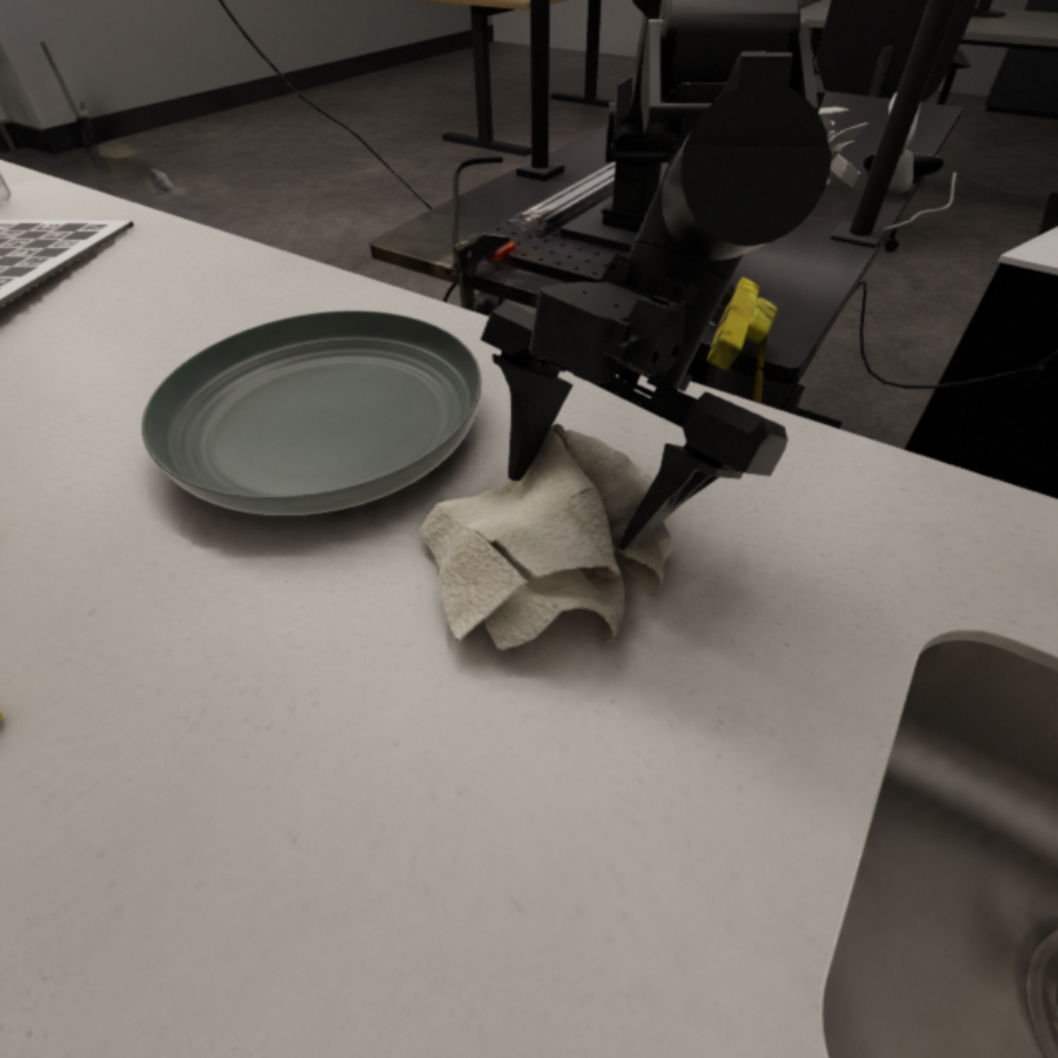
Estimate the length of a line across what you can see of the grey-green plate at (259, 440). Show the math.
Actual span: about 25.1 cm
Edges: (143, 441), (482, 385)
Span in pixels = sqrt((482 - 143)^2 + (441 - 385)^2) = 344 px
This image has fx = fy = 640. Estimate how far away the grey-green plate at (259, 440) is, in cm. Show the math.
Depth = focal length * actual span / span in pixels = 640 * 25.1 / 344 = 46.7 cm
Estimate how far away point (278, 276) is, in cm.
71.2
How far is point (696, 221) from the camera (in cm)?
25.4
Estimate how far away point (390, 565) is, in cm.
40.9
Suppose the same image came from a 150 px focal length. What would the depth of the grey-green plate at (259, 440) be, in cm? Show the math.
Depth = focal length * actual span / span in pixels = 150 * 25.1 / 344 = 10.9 cm
